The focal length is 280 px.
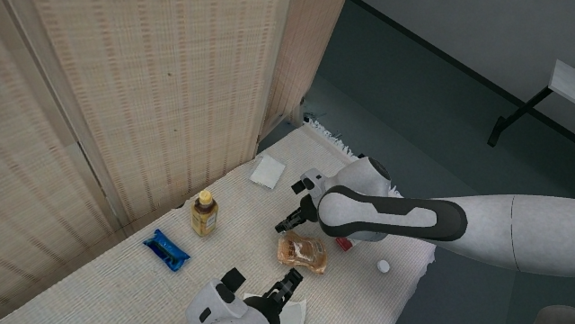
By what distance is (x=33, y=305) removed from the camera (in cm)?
64.6

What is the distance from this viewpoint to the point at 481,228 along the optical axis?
39.3cm

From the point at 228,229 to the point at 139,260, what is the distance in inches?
10.03

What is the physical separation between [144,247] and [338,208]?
589 mm

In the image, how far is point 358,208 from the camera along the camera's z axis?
0.489 meters

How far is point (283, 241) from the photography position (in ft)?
2.541

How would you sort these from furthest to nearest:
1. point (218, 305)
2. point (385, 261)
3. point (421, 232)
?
point (385, 261)
point (421, 232)
point (218, 305)

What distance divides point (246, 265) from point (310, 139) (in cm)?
59.2

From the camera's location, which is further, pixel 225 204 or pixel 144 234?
pixel 225 204

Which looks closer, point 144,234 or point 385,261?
point 144,234

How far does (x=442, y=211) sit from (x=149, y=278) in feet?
2.375

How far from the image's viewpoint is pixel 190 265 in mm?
781

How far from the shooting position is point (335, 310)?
0.809 meters

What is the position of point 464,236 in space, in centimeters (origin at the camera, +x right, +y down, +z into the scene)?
(25.6, 10.7, 39.8)

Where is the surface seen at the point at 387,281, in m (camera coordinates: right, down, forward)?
(0.329, 0.391, 0.904)

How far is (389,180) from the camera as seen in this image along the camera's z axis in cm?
59.6

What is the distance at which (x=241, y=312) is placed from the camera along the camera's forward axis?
355mm
